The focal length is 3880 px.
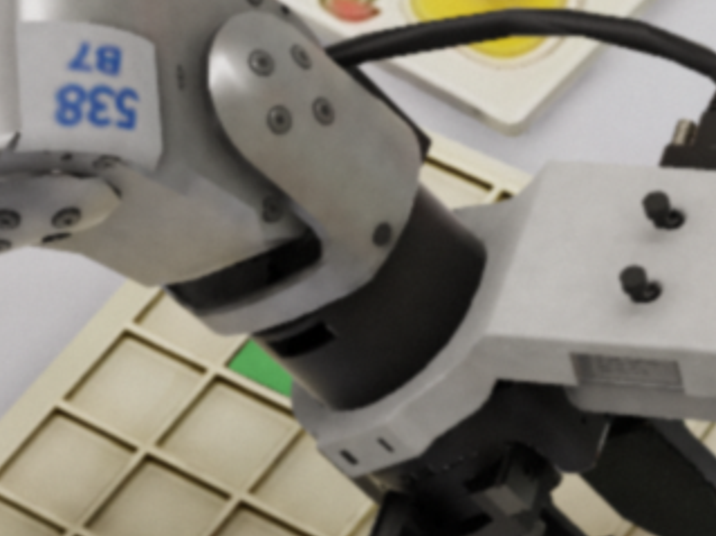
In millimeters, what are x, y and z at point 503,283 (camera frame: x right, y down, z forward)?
(30, 3, 795)

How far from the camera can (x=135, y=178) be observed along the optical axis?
75.5 cm

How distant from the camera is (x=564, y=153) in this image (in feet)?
3.355

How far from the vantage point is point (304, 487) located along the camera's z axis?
37.65 inches

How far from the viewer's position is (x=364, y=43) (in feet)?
2.747

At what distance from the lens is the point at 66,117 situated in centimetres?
73.7

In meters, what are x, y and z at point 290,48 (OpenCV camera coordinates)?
(-0.014, -0.044, 0.785)

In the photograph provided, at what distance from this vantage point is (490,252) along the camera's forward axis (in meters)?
0.820

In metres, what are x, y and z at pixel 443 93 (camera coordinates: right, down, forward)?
(0.023, -0.047, 1.034)

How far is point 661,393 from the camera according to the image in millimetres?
791

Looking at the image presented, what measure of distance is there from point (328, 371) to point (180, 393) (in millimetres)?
174

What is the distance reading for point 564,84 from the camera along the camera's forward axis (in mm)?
1033

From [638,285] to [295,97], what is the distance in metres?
0.078

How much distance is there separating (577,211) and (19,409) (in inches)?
8.78

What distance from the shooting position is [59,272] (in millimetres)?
1014

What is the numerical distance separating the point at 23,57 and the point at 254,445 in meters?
0.245

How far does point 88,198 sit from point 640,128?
301 millimetres

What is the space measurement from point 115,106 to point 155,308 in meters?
0.258
